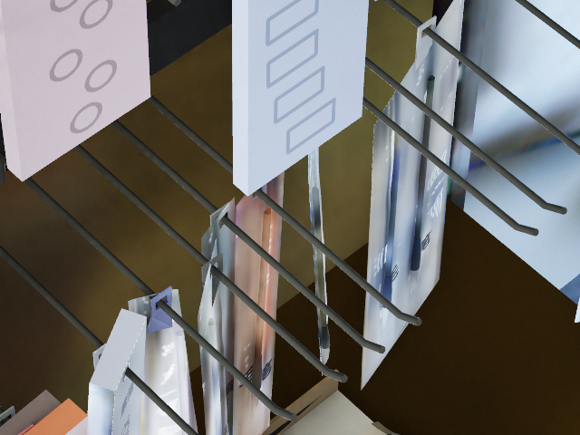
Please tell me whether the spot at pixel (205, 159) or the wire hook at (404, 91) is farther from the camera.
The spot at pixel (205, 159)
Please tell me whether the spot at pixel (556, 388) or the glossy flat packet at (316, 229) is farther from the camera.
The spot at pixel (556, 388)
Please tell me whether the spot at pixel (6, 25) or the spot at pixel (281, 284) is farther from the camera.
The spot at pixel (281, 284)
Please tell me whether the spot at pixel (61, 387) or the spot at pixel (171, 117) is farther from the camera.
The spot at pixel (61, 387)
What distance is the spot at pixel (88, 223) from the camera at? Report lengths in feet.
About 5.6 ft
For the log: distance between the glossy flat packet at (316, 229) and the spot at pixel (6, 25)? Report lengths in feet.
About 1.7 ft
I'm wondering how far the wire hook at (404, 91) is from the spot at pixel (556, 388). Report lengths in feet.
About 1.7 ft
How far is the spot at pixel (171, 117) to the spot at pixel (61, 387)? Report lengths in feet.
About 1.3 ft
